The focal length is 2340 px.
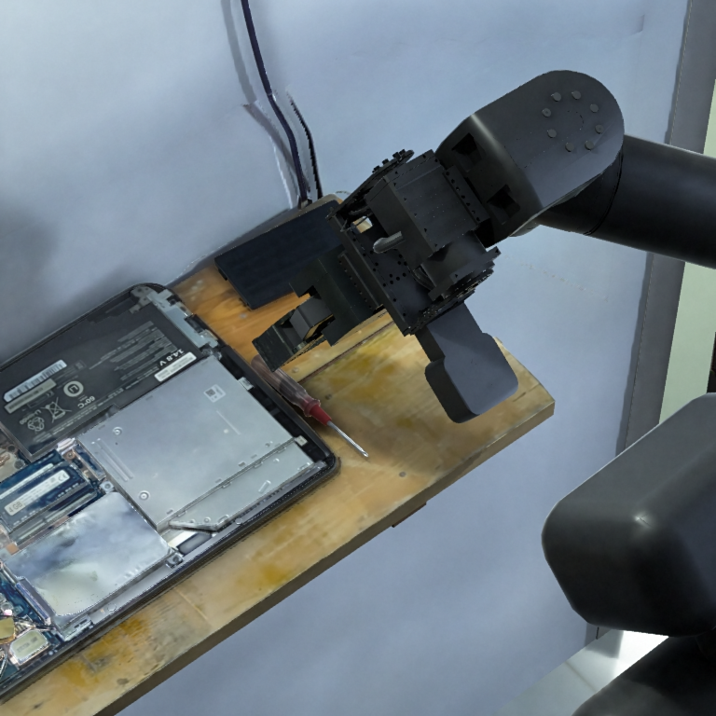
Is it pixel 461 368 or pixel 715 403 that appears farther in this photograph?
pixel 461 368

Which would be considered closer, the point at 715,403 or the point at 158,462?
the point at 715,403

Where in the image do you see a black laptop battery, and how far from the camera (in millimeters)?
[107,376], 1788 millimeters

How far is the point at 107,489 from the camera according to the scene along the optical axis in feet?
5.681

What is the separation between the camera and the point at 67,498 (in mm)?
1725

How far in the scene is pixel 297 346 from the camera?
5.521ft

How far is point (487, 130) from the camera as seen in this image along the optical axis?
1502 millimetres

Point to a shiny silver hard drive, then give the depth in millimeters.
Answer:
[48, 571], 1687 millimeters

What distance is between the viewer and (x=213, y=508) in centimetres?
171.9

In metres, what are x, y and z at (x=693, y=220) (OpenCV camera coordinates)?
(0.227, -0.093, 1.587)

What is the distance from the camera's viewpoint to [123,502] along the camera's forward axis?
5.653ft

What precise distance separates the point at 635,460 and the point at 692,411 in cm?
4.9

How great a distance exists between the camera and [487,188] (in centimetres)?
152.6

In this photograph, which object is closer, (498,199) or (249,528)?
(498,199)

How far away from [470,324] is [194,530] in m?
0.278

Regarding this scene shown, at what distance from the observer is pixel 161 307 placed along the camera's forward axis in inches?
72.22

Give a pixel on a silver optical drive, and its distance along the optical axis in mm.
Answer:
(227, 433), 1756 mm

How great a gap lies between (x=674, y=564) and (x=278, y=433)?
63.9cm

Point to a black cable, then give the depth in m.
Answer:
[246,5], 1.708 m

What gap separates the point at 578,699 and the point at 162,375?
50.56 inches

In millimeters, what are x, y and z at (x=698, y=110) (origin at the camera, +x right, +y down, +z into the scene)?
(332, -241, 2281)
